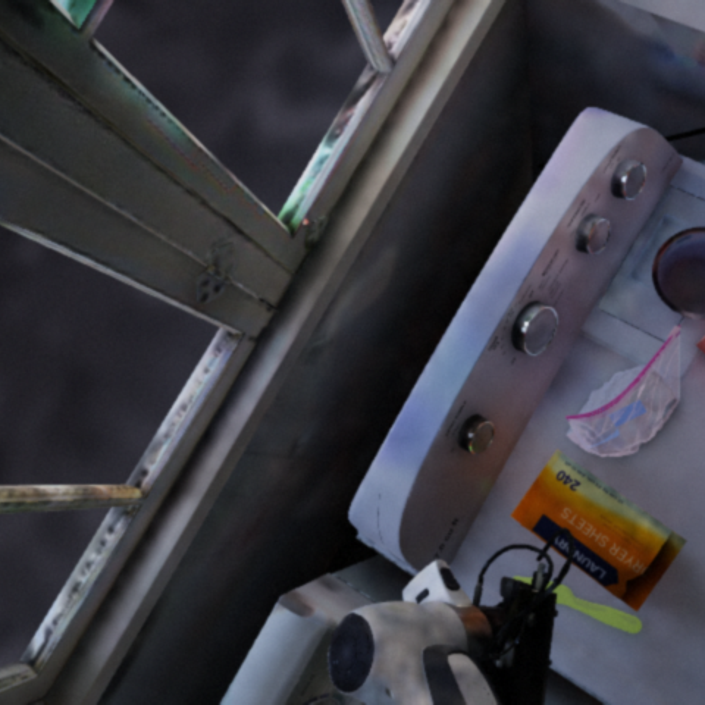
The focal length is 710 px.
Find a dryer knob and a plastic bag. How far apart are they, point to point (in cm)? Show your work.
Dryer knob: at (478, 435), depth ≈ 90.5 cm
Plastic bag: at (629, 413), depth ≈ 90.4 cm
Offset across the image ≈ 19.5 cm
Depth offset = 90.5 - 90.4 = 0.1 cm
Distance = √(offset across the image² + depth offset²) = √(19.5² + 0.1²) = 19.5 cm
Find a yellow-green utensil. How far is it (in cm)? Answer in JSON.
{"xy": [566, 595], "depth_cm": 96.4}
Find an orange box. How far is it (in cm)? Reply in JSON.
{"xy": [630, 575], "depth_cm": 82.5}
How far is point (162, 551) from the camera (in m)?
0.921
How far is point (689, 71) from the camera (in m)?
1.089
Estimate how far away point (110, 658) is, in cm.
91.6
